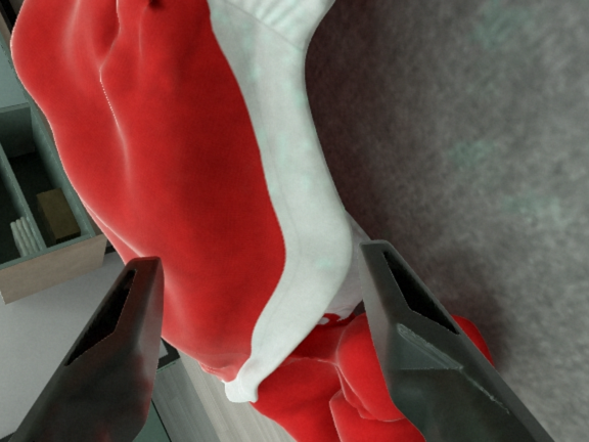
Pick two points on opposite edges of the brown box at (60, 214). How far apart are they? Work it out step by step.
Real span ≈ 11.5 cm
Opposite edges: (43, 222), (71, 209)
Span in the image = sqrt((71 - 43)^2 + (222 - 209)^2) = 31 px
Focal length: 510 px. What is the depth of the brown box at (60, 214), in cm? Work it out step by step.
Distance from the camera = focal length * real span / span in the image = 510 * 11.5 / 31 = 189.2 cm
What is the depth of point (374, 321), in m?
0.088
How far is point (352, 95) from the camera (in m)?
0.146
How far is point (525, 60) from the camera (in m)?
0.100
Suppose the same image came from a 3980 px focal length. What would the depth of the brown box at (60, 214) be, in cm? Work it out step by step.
Distance from the camera = focal length * real span / span in the image = 3980 * 11.5 / 31 = 1476.5 cm
